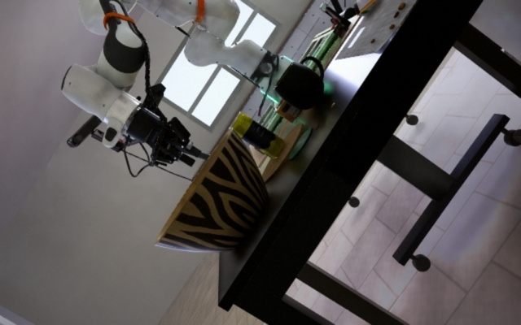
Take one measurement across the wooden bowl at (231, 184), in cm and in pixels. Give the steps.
True size: about 23.8 cm
Edges: (191, 251), (253, 158)
Apparent size = sqrt((253 - 191)^2 + (251 - 158)^2) = 112 px
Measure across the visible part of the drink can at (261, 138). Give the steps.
True size: about 14.4 cm
Edges: (233, 120), (281, 151)
Apparent size = sqrt((281 - 233)^2 + (151 - 120)^2) = 57 px
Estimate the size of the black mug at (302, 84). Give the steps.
True size: about 14.0 cm
Edges: (289, 103), (319, 61)
Apparent size = sqrt((319 - 289)^2 + (103 - 61)^2) = 52 px
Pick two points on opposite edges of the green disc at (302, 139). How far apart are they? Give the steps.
True size: about 8.8 cm
Edges: (290, 159), (311, 127)
Apparent size = sqrt((311 - 290)^2 + (159 - 127)^2) = 38 px
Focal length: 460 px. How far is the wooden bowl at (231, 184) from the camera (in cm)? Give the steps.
Distance from the camera = focal length * true size / apparent size = 460 * 23.8 / 112 = 97.8 cm
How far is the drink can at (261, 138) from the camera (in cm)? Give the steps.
Distance from the camera = focal length * true size / apparent size = 460 * 14.4 / 57 = 116.2 cm
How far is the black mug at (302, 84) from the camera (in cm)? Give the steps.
Distance from the camera = focal length * true size / apparent size = 460 * 14.0 / 52 = 123.8 cm
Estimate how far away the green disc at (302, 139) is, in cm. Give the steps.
Distance from the camera = focal length * true size / apparent size = 460 * 8.8 / 38 = 106.5 cm
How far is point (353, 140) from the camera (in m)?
0.888
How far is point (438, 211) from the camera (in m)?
1.617
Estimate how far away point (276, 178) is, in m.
1.070
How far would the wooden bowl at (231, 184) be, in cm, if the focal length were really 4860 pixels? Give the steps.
Distance from the camera = focal length * true size / apparent size = 4860 * 23.8 / 112 = 1032.8 cm
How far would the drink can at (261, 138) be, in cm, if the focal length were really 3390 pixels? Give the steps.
Distance from the camera = focal length * true size / apparent size = 3390 * 14.4 / 57 = 856.4 cm
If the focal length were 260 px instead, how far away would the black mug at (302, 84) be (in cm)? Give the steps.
Distance from the camera = focal length * true size / apparent size = 260 * 14.0 / 52 = 70.0 cm
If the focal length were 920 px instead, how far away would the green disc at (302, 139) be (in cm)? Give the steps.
Distance from the camera = focal length * true size / apparent size = 920 * 8.8 / 38 = 213.1 cm
